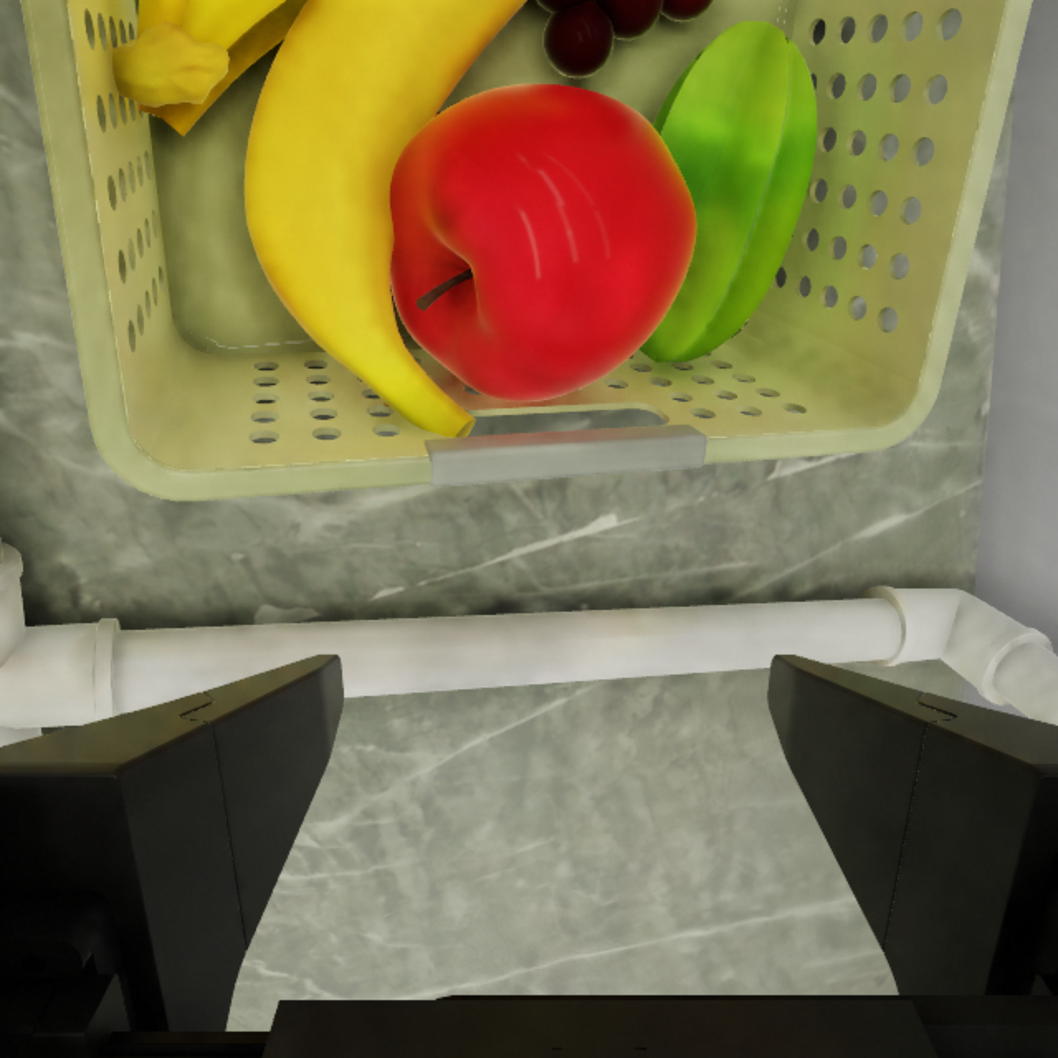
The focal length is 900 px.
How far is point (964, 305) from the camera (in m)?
0.337
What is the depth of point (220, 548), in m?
0.286
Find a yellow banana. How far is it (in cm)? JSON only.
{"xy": [356, 66], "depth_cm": 20.7}
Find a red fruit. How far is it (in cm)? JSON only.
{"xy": [508, 212], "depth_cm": 19.9}
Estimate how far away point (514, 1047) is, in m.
0.064
